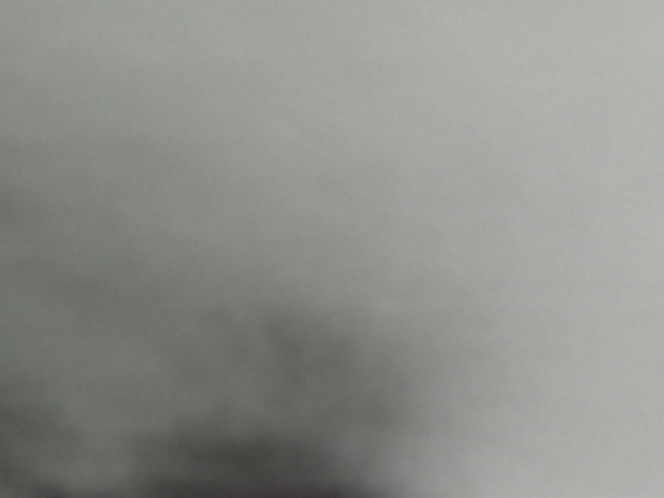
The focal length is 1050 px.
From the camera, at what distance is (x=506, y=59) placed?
0.08 metres

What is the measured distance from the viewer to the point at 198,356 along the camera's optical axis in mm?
101

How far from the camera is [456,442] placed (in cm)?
11.0

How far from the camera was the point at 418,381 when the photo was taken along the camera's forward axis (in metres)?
0.10

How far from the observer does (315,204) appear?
3.41 inches

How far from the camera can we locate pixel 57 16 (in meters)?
0.07

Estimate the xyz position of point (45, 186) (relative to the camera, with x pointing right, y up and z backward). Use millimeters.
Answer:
(-23, 5, -86)

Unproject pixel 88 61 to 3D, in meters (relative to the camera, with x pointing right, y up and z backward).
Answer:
(-0.017, 0.013, -0.078)

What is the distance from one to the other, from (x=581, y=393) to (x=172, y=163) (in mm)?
47

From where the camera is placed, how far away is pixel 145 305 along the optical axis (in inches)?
3.79

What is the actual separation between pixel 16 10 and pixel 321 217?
28 mm

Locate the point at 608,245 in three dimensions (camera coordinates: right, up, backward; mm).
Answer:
(24, 0, -89)

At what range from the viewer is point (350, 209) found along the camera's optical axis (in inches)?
3.42

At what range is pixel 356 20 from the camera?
74 mm
